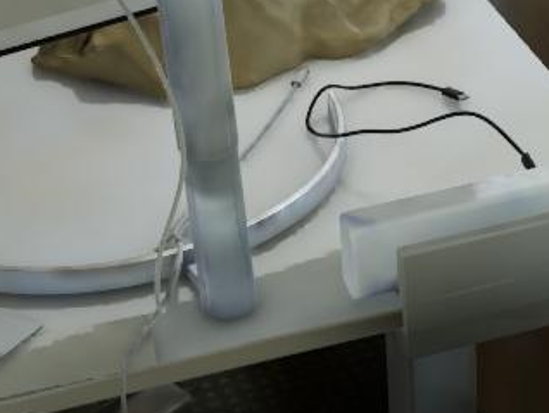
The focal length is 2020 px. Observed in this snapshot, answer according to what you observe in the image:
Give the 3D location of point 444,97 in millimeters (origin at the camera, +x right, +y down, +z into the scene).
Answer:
(151, -96, 1783)

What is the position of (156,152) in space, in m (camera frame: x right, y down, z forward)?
(-0.101, -0.046, 1.739)

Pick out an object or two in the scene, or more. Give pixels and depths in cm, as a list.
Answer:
- black charging cable (446, 90): 177.2 cm

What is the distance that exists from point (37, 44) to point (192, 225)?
0.584 feet

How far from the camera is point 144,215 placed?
65.30 inches

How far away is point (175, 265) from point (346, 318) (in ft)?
0.463

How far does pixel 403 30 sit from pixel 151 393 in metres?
1.113

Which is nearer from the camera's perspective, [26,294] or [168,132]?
[26,294]

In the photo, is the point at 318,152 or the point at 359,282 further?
the point at 318,152

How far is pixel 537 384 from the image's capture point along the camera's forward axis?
2274mm

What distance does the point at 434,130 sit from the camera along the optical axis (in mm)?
1738

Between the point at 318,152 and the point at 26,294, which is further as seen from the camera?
the point at 318,152

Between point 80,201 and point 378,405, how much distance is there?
1.356m

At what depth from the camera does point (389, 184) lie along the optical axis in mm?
1671

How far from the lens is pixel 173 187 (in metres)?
1.691

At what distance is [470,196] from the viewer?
59.59 inches

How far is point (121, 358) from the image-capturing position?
58.81 inches

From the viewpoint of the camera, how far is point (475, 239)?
1508mm
